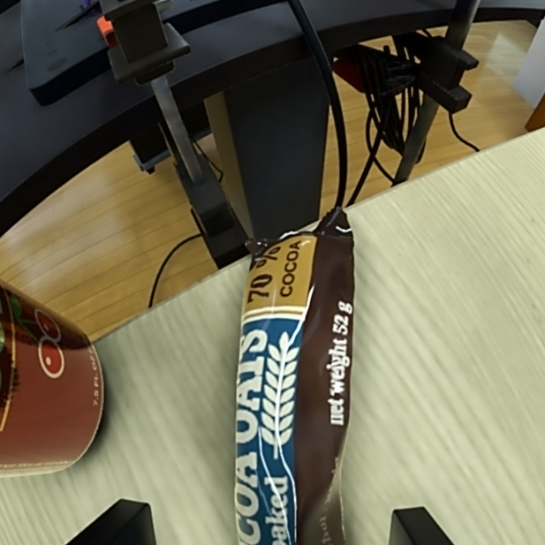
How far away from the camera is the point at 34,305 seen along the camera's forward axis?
0.080 metres

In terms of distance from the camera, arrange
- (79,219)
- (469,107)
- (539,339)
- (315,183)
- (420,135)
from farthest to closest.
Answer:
(469,107) → (79,219) → (315,183) → (420,135) → (539,339)

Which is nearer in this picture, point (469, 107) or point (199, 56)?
point (199, 56)

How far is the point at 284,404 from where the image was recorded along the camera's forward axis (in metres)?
0.074

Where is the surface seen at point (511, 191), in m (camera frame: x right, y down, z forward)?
(0.113, -0.042, 0.132)

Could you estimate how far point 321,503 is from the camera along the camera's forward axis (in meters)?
0.064

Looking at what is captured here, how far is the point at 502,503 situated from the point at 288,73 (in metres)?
0.280

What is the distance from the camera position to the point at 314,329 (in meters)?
0.083

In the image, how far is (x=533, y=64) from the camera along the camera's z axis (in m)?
1.105

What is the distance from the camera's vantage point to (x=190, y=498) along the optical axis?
0.088m

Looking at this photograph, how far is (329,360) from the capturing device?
8.4 centimetres

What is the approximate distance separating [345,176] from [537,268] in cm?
12.8

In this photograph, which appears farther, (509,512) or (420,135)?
(420,135)

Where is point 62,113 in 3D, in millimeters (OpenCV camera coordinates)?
(-94, -73, 122)

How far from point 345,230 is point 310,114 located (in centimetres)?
21.8

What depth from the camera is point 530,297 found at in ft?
0.358

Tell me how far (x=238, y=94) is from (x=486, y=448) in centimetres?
24.7

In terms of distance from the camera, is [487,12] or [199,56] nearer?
[199,56]

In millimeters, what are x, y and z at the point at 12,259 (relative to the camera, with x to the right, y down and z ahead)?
(-970, -75, 1022)

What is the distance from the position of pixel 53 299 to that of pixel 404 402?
111.5 cm

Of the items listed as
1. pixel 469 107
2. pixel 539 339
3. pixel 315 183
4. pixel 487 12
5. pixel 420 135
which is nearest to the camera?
pixel 539 339

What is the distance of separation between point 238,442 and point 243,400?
0.010 meters

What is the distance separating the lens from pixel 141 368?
4.23 inches
